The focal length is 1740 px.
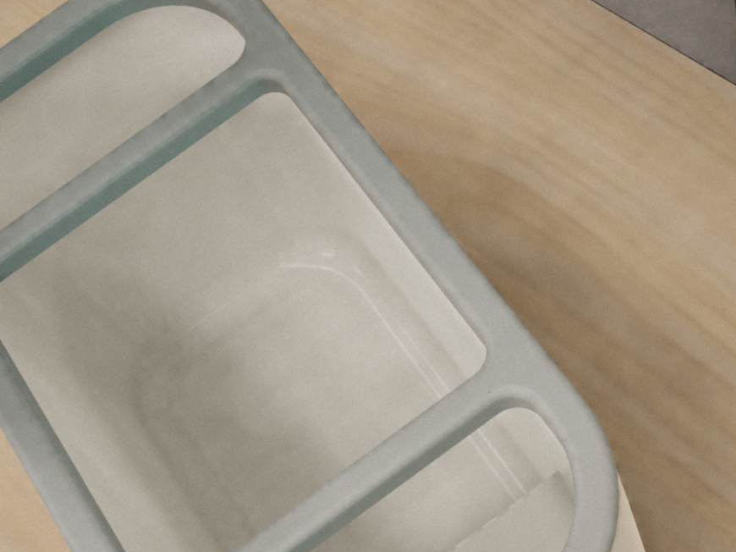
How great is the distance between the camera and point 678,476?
371mm

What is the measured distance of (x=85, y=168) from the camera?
0.358m

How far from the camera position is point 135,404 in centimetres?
40.4

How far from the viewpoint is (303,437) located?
396 mm

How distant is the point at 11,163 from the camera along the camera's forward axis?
345 mm

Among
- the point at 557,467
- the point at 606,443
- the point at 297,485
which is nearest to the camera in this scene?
the point at 606,443

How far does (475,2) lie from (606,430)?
0.121m

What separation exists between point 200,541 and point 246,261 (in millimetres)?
74

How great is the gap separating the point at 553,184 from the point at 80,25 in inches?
5.23

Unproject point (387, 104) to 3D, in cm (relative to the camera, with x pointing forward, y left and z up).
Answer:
(43.2, -0.5, 4.3)

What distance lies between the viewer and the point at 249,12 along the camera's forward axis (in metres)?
0.311

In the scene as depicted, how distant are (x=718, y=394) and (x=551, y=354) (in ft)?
0.127

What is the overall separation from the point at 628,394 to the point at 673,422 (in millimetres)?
12

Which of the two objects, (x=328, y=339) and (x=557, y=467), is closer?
(x=557, y=467)

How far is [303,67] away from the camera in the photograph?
0.993ft

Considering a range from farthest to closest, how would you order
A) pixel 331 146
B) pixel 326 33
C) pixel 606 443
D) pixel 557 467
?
pixel 326 33 → pixel 557 467 → pixel 331 146 → pixel 606 443

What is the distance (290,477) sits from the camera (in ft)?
1.289

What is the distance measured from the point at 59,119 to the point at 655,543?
5.94 inches

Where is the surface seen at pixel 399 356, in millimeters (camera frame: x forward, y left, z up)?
(399, -7, -18)

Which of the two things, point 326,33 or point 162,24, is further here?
point 326,33

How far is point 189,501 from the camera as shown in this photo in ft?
1.273

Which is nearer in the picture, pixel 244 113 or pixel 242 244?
pixel 244 113

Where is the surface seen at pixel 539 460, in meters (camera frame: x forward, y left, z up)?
(0.357, -0.035, -0.038)
